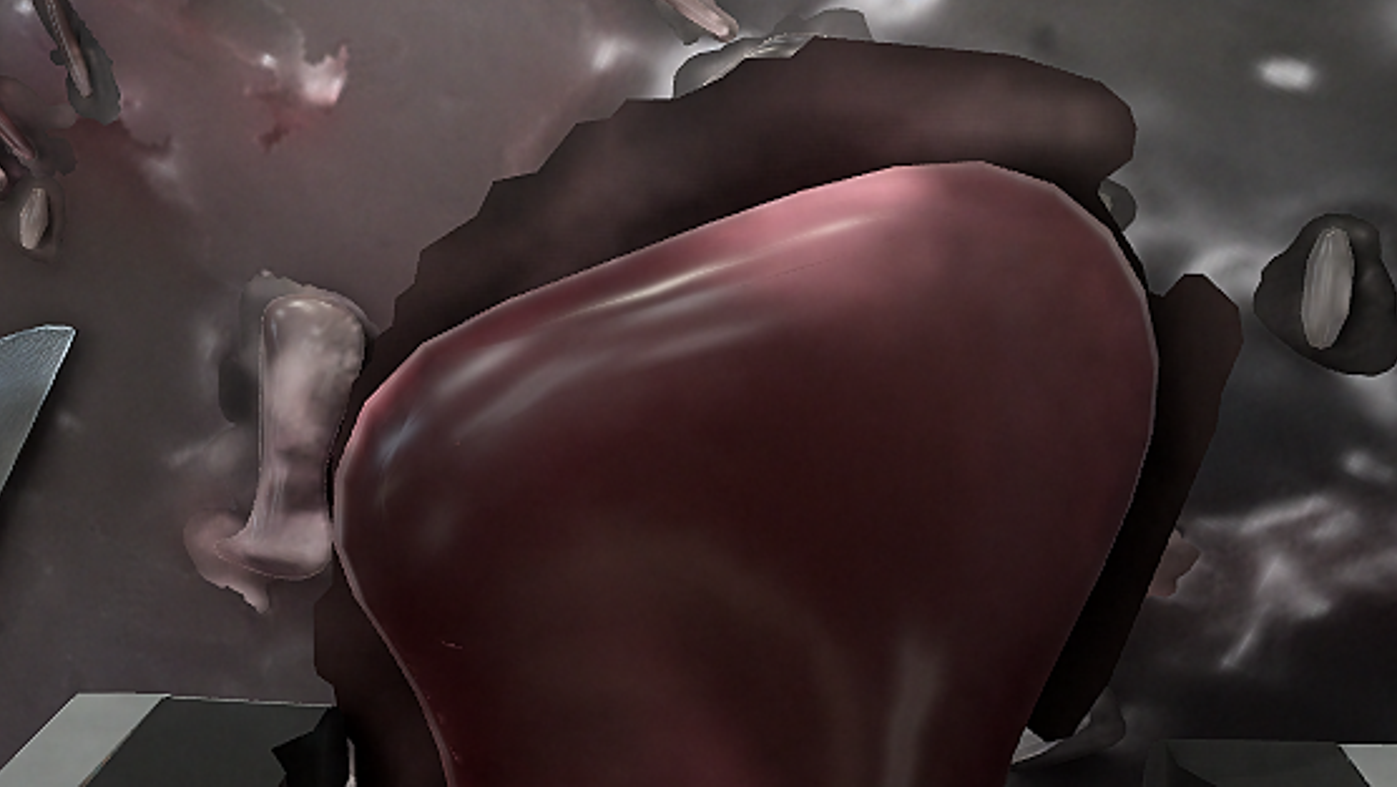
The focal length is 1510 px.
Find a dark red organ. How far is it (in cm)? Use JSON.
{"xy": [772, 554], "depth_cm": 7.2}
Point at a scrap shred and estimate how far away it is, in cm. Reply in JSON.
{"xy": [1302, 300], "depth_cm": 29.4}
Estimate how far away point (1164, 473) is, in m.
0.083
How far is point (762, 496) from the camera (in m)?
0.071
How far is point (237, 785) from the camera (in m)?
0.076
